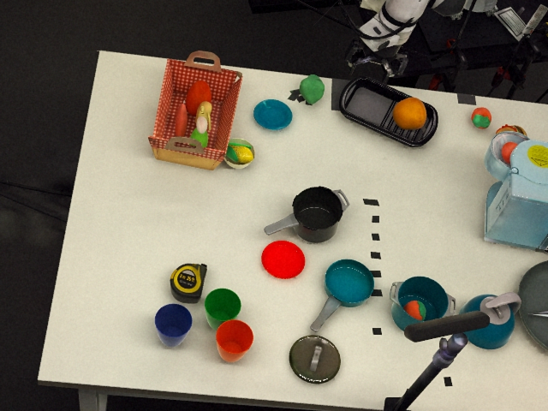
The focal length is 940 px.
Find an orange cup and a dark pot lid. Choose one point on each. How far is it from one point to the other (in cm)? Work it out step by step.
Orange cup: pixel (233, 334), depth ≈ 200.2 cm
Dark pot lid: pixel (310, 357), depth ≈ 201.5 cm
Gap in the image plane ≈ 17.3 cm
Depth gap = 201.5 - 200.2 = 1.3 cm
Distance = sqrt(gap in the image plane^2 + depth gap^2) = sqrt(17.3^2 + 1.3^2) = 17.3 cm
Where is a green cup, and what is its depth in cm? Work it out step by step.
Pixel: (225, 301)
Edges: (206, 315), (237, 296)
Size in the image = sqrt((237 - 206)^2 + (315 - 296)^2) = 36 px
Real size ≈ 8.0 cm
Depth = focal length * real size / size in the image = 940 * 8.0 / 36 = 208.9 cm
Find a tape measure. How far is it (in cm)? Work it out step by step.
Pixel: (182, 290)
Edges: (182, 302), (191, 263)
Size in the image = sqrt((191 - 182)^2 + (302 - 263)^2) = 40 px
Real size ≈ 8.8 cm
Depth = focal length * real size / size in the image = 940 * 8.8 / 40 = 206.8 cm
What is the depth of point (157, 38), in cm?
348.9
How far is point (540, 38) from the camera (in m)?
2.65
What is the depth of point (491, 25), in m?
2.63
